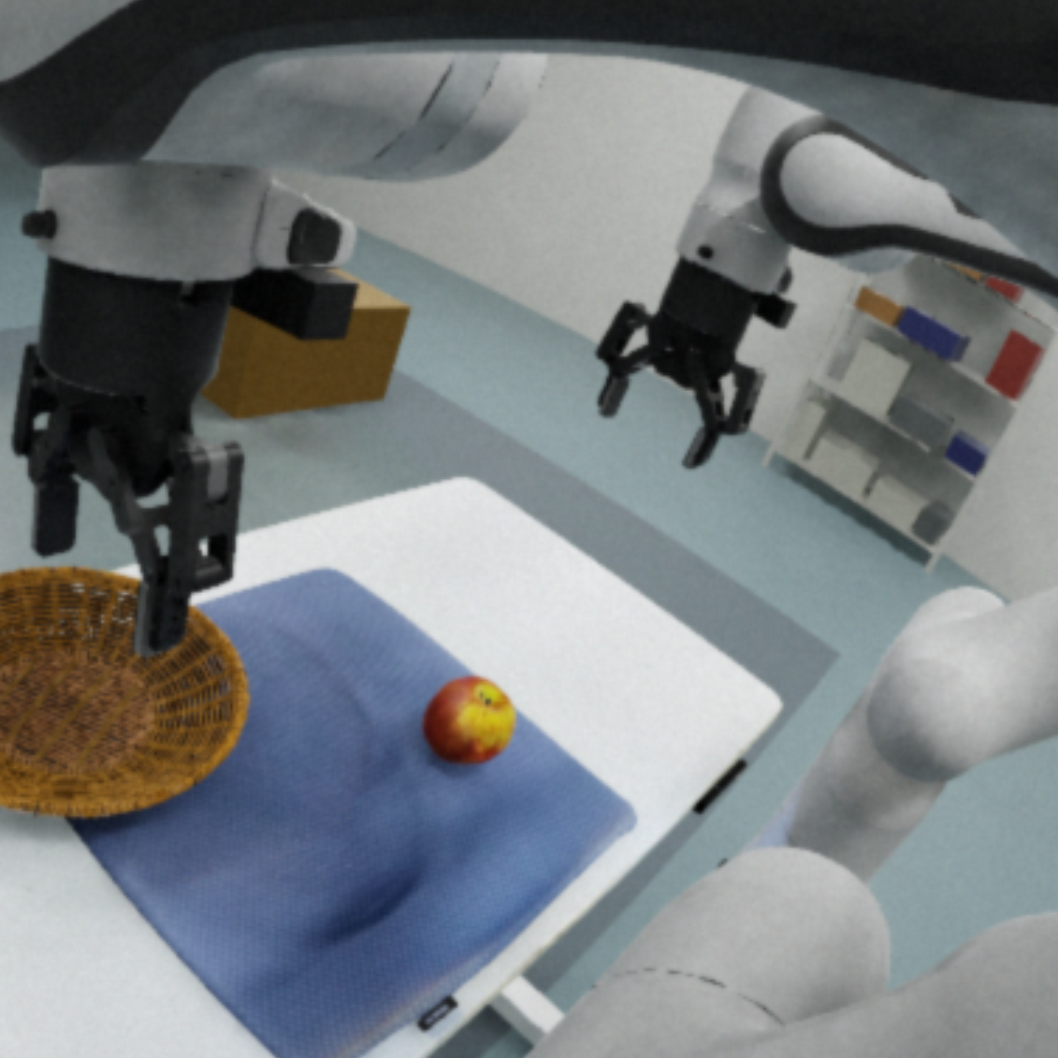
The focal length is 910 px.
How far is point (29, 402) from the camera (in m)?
0.386
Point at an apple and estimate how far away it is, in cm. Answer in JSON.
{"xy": [467, 736], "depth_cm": 74.6}
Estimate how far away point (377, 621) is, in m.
0.930
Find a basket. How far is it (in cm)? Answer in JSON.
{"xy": [32, 697], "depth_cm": 70.4}
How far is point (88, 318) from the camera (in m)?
0.301
